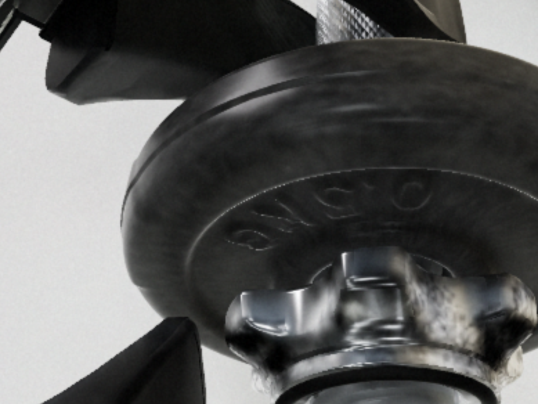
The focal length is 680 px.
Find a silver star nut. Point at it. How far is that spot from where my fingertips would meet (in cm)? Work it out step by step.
Where the fingertips would meet: at (387, 366), depth ≈ 12.5 cm
Silver star nut: at (309, 350), depth ≈ 10.2 cm
Forward = object depth - fingertip depth = 10.2 - 12.5 = -2.3 cm
Right of the fingertips ≈ -1.3 cm
Down from the fingertips ≈ -0.5 cm
Distance = √(forward² + right² + down²) = √((-2.3)² + (-1.3)² + (-0.5)²) = 2.7 cm
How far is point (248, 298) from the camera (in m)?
0.11
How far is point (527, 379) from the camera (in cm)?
54.8
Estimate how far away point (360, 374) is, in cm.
9.8
